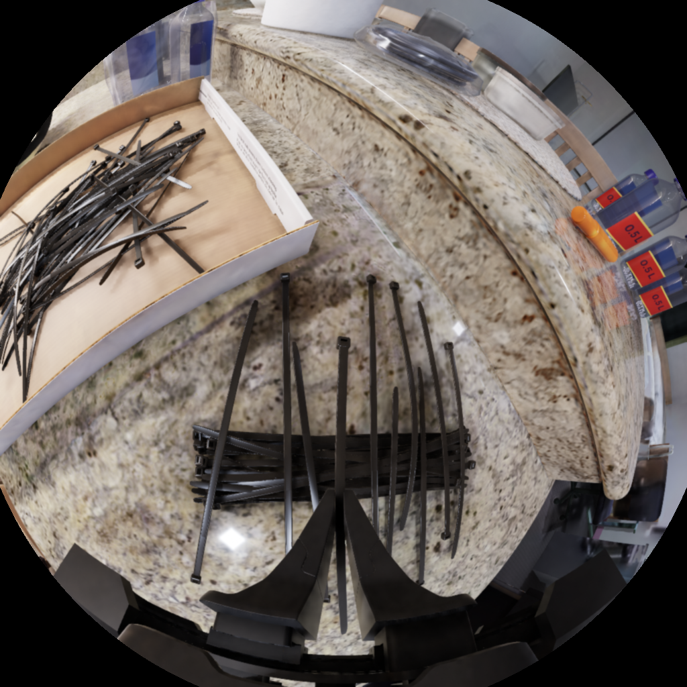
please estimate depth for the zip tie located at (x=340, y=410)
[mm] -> 119
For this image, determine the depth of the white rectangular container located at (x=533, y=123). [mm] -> 191
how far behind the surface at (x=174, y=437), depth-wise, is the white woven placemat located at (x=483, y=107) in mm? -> 35
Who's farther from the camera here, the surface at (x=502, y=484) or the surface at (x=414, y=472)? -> surface at (x=502, y=484)
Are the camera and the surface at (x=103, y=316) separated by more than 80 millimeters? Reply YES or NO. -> YES
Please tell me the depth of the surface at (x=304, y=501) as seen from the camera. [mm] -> 144
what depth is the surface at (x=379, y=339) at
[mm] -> 191
